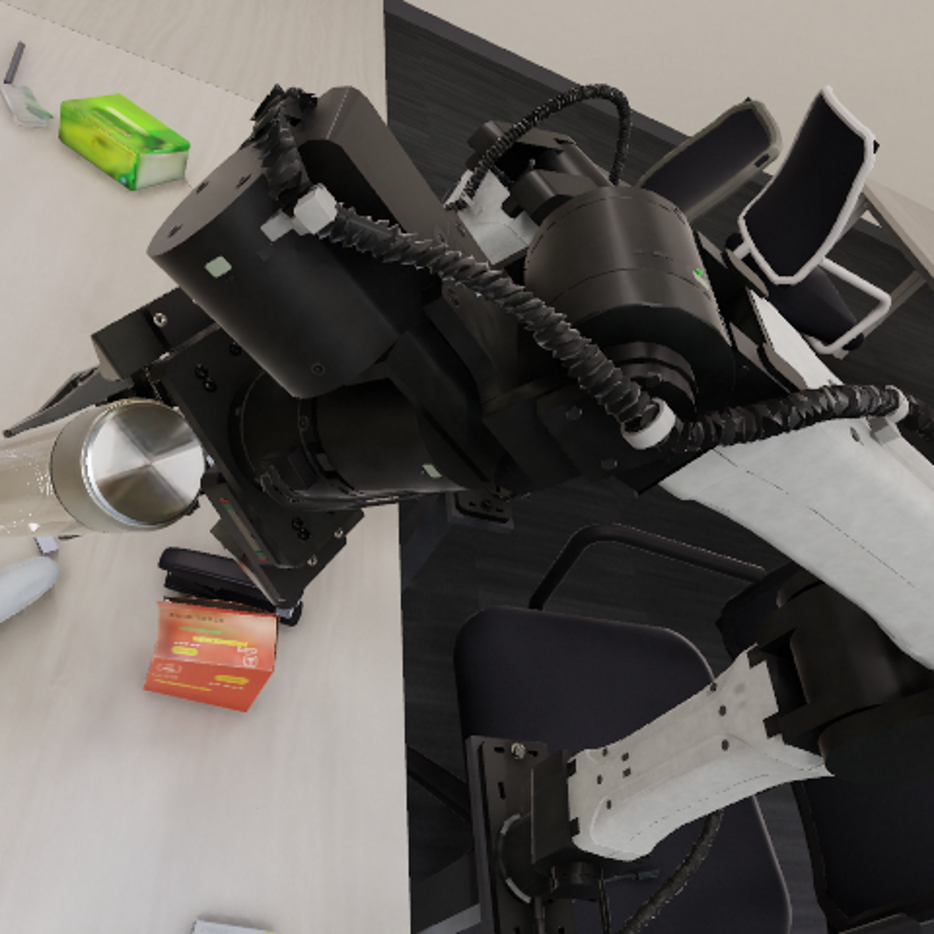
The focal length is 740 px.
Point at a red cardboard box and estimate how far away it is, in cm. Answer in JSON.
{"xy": [201, 662], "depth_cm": 55.5}
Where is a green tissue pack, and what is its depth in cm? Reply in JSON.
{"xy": [129, 129], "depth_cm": 97.5}
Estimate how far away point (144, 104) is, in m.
1.135
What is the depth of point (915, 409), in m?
0.246
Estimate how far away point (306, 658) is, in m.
0.676
